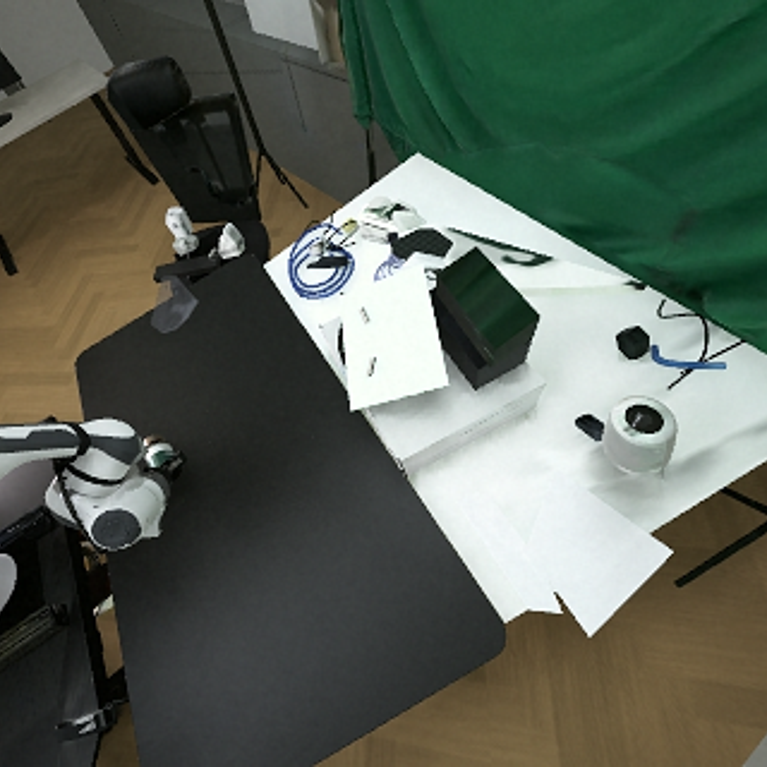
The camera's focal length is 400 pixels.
How wide is the white board near (394, 319), so I know how far to open the claw?
a: 20.5 centimeters
b: 39.2 centimeters
c: 143.1 centimeters
d: 74.9 centimeters
=> a: 20.5 centimeters
Which lies at a shorter distance from the camera: the translucent flat sheet near (180, 300) or the white board near (394, 319)?
a: the translucent flat sheet
b: the white board
=> b: the white board
